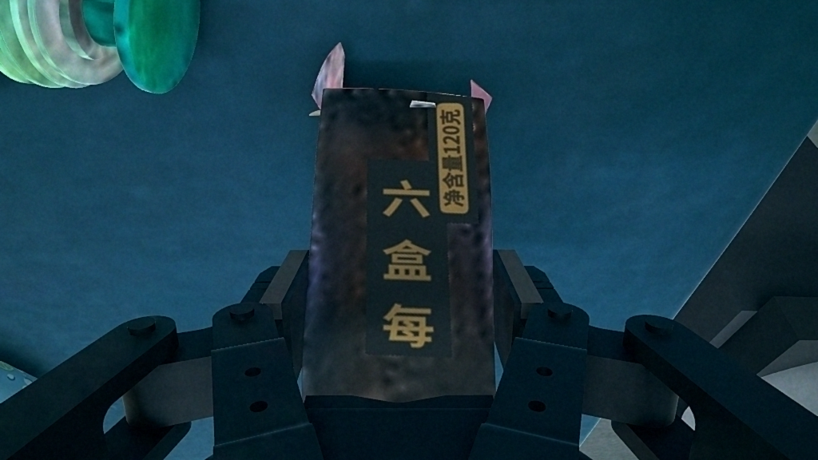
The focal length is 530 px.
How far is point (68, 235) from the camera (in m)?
0.234
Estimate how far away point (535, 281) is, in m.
0.139
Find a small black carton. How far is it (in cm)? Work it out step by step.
Pixel: (429, 184)
Opposite edges: (311, 222), (491, 222)
Size in the image = 491 - 311 = 180 px
Actual size ≈ 4.9 cm
Depth = focal length · actual size / size in the image = 530 · 4.9 / 180 = 14.4 cm
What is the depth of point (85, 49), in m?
0.138
